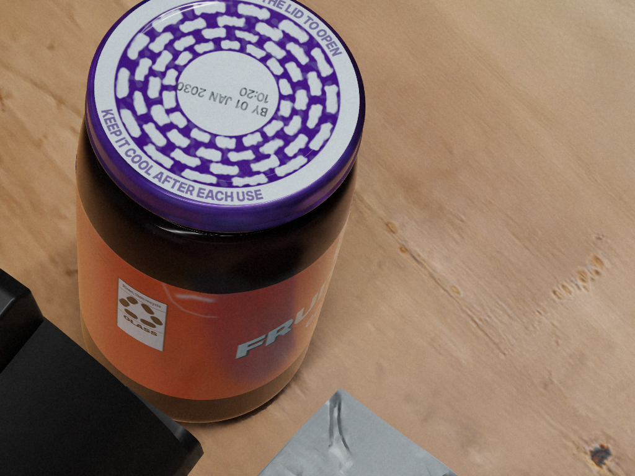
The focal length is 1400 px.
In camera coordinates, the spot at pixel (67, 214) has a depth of 45.6 centimetres.
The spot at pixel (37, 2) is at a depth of 49.4 centimetres.
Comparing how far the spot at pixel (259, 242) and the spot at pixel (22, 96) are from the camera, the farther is the spot at pixel (22, 96).
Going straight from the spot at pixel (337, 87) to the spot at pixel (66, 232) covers 15.1 centimetres.
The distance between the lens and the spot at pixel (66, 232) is 45.3 centimetres.
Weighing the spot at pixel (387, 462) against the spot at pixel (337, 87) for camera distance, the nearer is the spot at pixel (337, 87).
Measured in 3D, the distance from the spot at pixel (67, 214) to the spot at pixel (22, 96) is 4.8 centimetres.
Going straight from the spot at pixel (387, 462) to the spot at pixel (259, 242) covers 12.6 centimetres.
